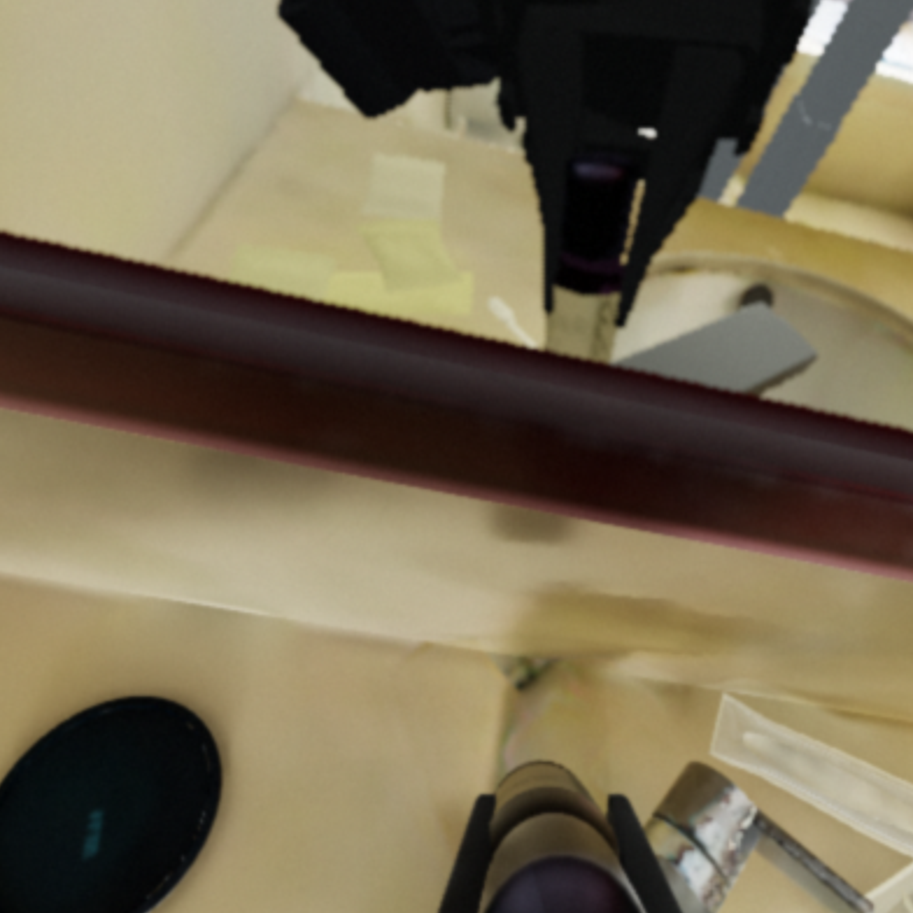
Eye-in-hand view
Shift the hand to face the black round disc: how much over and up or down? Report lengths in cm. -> 18.1 left, 13.6 down
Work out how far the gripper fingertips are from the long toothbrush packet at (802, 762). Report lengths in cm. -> 24.7
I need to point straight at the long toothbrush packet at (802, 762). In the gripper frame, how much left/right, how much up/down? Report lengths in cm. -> 13.9 right, 16.8 down
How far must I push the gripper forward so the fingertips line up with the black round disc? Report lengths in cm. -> 7.0
